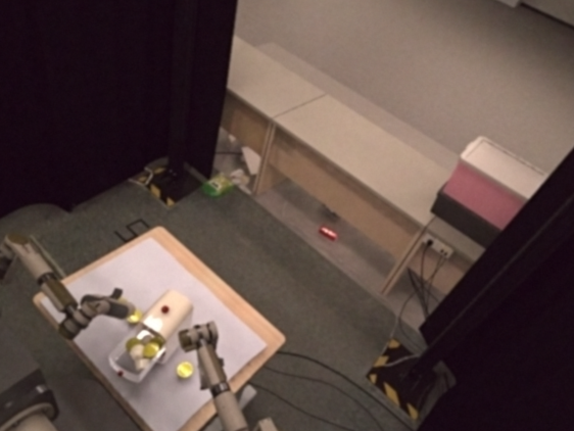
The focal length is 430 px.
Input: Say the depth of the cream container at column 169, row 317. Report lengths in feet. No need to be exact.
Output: 5 feet.
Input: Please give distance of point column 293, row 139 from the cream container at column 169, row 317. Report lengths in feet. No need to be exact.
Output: 5 feet.
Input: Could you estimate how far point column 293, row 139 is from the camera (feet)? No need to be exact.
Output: 9 feet.
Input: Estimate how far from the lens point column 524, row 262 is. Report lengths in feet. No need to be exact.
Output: 6 feet.
